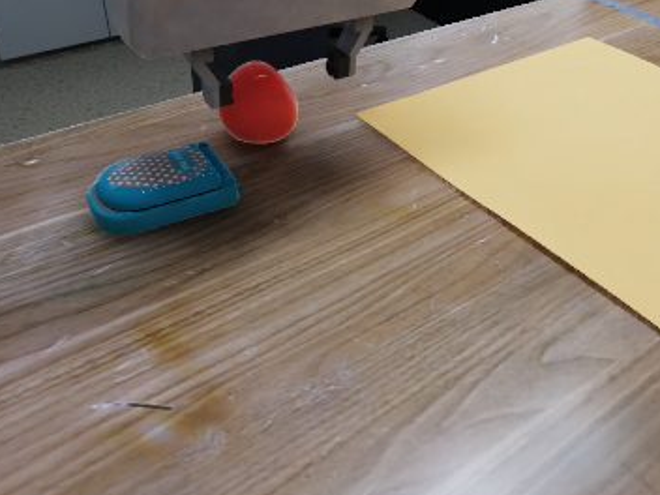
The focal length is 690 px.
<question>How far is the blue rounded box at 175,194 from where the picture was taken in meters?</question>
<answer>About 0.433 meters.</answer>
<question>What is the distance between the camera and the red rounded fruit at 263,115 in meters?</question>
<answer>About 0.490 meters.</answer>
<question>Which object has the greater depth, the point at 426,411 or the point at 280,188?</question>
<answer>The point at 280,188.</answer>
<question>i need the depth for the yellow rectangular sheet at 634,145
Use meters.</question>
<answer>About 0.533 meters.</answer>
